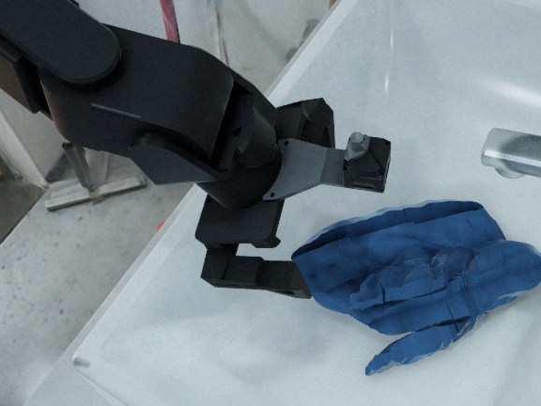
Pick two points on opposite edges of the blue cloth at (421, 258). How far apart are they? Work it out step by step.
Real span ≈ 12.9 cm
Opposite edges: (386, 207), (470, 330)
Span in pixels = √((470 − 386)² + (330 − 207)²) = 149 px
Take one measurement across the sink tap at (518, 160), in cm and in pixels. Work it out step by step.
Real span ≈ 3.0 cm
Opposite edges: (515, 178), (524, 132)
Span in pixels = √((524 − 515)² + (178 − 132)²) = 47 px
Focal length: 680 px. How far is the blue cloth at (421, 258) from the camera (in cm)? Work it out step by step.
Depth = focal length × real span / span in pixels = 680 × 12.9 / 149 = 58.9 cm
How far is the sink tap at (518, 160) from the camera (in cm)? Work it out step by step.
Depth = focal length × real span / span in pixels = 680 × 3.0 / 47 = 43.4 cm
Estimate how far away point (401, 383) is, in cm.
58.6
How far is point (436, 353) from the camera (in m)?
0.602
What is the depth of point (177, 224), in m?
0.592
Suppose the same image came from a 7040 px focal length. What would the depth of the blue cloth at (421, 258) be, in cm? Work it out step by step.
Depth = focal length × real span / span in pixels = 7040 × 12.9 / 149 = 609.5 cm
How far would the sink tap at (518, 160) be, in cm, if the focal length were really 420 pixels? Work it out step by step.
Depth = focal length × real span / span in pixels = 420 × 3.0 / 47 = 26.8 cm
